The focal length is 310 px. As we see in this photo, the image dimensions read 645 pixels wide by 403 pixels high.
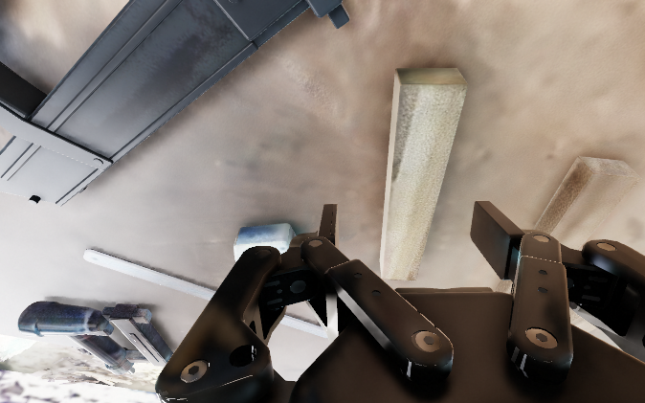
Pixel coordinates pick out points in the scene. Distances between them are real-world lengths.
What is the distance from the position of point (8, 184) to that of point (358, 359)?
352 millimetres

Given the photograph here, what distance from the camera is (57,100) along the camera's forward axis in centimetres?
21.9

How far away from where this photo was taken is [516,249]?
0.384ft

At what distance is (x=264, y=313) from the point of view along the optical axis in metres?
0.117

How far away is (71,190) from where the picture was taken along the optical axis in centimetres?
28.6

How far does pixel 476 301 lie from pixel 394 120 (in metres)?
0.164

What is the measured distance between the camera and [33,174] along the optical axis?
274mm

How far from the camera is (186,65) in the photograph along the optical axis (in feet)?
0.645

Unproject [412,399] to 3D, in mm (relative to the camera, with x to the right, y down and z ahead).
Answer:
(18, 40, 62)

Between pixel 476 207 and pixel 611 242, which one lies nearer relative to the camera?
pixel 611 242

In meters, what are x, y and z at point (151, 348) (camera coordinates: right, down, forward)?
(-0.285, 0.249, 0.549)

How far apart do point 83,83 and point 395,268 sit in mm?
308

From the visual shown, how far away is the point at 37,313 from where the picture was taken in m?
0.461

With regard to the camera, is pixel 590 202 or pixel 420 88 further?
pixel 590 202

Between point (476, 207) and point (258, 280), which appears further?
point (476, 207)

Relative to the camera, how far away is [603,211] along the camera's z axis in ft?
0.883

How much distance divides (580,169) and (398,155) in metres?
0.162
